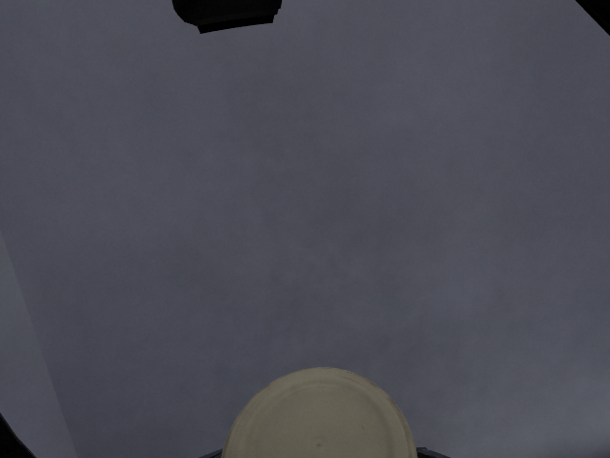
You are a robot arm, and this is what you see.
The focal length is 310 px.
The camera's distance to the surface at (x=414, y=374) is greater than its distance to the surface at (x=322, y=157) by 10.0 cm.
Measured point to point, the surface at (x=414, y=374) and the surface at (x=572, y=247) are 24.4 cm apart.
Looking through the camera, the surface at (x=572, y=247) is about 34.9 cm away.
